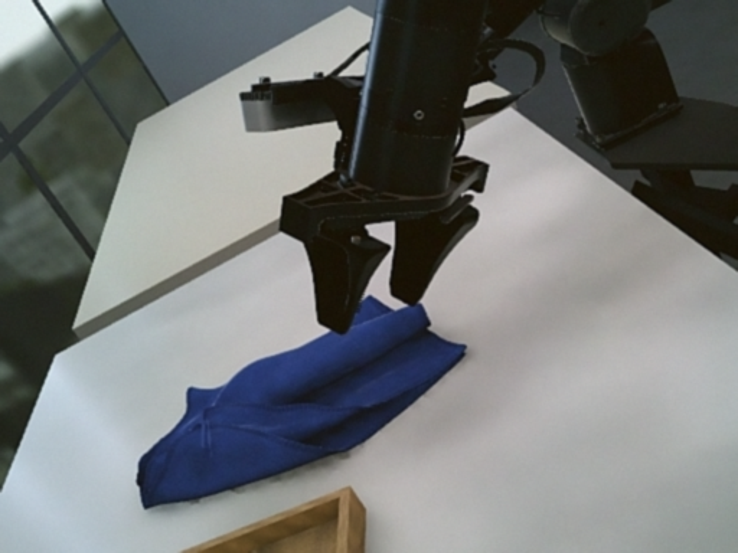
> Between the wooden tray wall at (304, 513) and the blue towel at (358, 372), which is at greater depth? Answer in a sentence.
For the wooden tray wall at (304, 513) versus the blue towel at (358, 372), the deeper object is the blue towel.
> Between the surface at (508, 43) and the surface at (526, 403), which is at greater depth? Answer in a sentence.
For the surface at (508, 43) versus the surface at (526, 403), the deeper object is the surface at (526, 403).
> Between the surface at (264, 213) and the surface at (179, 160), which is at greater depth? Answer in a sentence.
For the surface at (264, 213) versus the surface at (179, 160), the deeper object is the surface at (179, 160).
